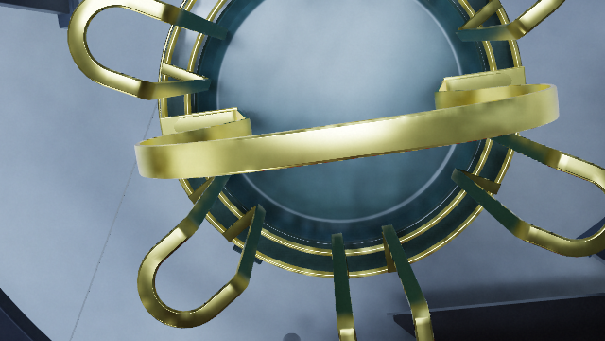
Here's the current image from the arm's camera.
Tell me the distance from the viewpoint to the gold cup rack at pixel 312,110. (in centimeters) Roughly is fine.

About 39 centimeters.

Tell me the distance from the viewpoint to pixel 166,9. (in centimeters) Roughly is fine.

About 23 centimeters.

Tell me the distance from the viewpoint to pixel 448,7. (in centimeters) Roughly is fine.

About 37 centimeters.

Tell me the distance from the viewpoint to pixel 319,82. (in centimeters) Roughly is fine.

About 39 centimeters.

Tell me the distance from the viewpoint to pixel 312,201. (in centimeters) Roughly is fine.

About 40 centimeters.

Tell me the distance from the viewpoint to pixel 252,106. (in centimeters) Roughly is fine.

About 39 centimeters.

